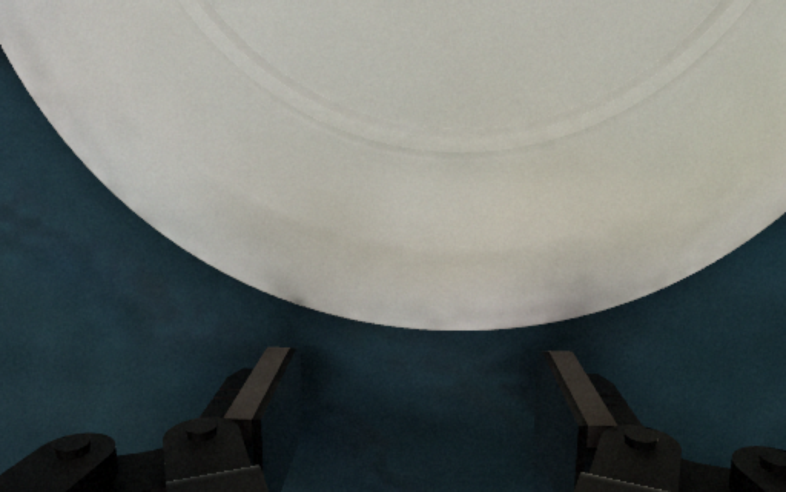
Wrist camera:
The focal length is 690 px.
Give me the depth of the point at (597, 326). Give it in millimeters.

157

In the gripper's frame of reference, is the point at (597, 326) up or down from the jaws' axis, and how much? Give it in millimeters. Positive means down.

-13

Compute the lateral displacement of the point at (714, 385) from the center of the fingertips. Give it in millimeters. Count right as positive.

68

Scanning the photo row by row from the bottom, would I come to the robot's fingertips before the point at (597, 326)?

yes

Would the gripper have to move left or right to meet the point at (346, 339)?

left

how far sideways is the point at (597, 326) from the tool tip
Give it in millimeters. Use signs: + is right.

41

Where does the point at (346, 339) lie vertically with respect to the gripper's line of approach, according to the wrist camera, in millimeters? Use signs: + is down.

-10

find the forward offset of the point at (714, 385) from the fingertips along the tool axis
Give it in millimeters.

9

